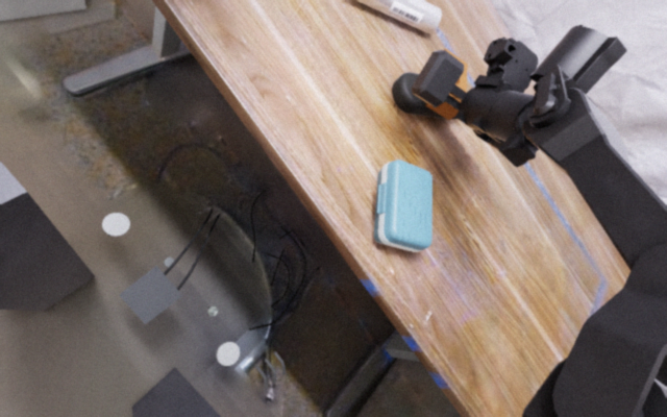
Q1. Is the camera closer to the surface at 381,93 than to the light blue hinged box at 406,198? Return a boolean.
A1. False

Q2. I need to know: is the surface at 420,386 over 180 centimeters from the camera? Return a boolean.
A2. False

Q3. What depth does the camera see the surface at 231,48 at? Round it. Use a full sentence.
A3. The camera sees the surface at 231,48 at a depth of 44 centimeters.

